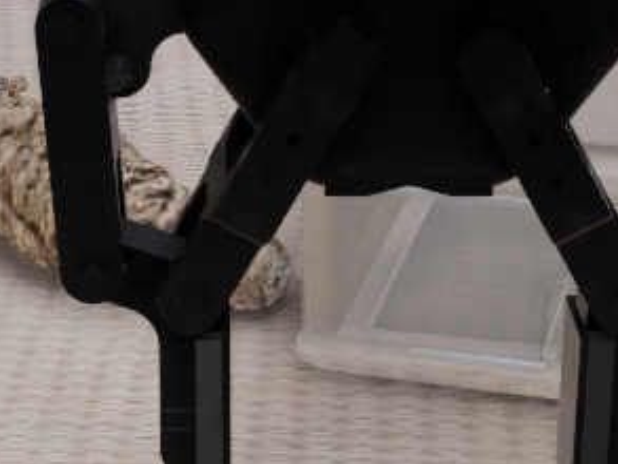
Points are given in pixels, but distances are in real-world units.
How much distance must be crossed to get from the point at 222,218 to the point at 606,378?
0.081 metres

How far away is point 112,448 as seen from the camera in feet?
2.300

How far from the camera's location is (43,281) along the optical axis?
0.805 meters

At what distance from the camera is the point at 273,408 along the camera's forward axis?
2.373ft

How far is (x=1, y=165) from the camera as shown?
0.812 m

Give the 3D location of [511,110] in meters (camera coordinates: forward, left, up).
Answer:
(0.475, -0.036, 0.022)

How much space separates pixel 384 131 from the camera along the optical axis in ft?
1.585

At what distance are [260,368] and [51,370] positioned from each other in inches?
2.33

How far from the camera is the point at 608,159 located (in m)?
0.714

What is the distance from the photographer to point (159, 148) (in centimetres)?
91.4

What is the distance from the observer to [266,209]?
1.579ft

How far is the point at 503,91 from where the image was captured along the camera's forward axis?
0.472m

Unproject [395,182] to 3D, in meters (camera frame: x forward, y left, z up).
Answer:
(0.488, -0.016, 0.009)

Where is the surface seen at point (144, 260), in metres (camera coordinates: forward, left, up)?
(0.495, 0.031, -0.005)
